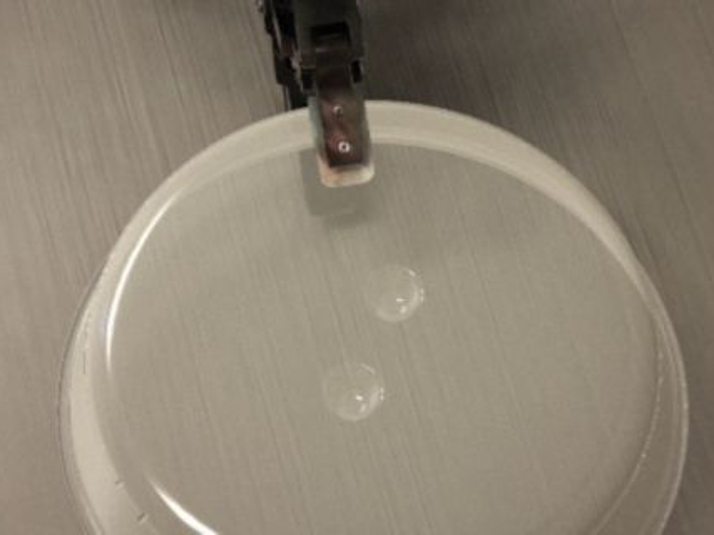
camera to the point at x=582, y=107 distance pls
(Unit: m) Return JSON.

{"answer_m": 1.49}

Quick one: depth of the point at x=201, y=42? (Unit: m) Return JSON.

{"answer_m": 1.51}

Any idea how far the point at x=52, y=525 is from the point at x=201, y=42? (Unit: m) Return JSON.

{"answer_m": 0.25}

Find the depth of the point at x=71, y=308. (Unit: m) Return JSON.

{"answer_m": 1.43}

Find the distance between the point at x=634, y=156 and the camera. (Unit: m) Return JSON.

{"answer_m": 1.47}

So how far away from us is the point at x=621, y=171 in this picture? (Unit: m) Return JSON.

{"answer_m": 1.47}

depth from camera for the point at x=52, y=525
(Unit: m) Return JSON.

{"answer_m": 1.38}

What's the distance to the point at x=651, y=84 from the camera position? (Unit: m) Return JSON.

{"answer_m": 1.49}

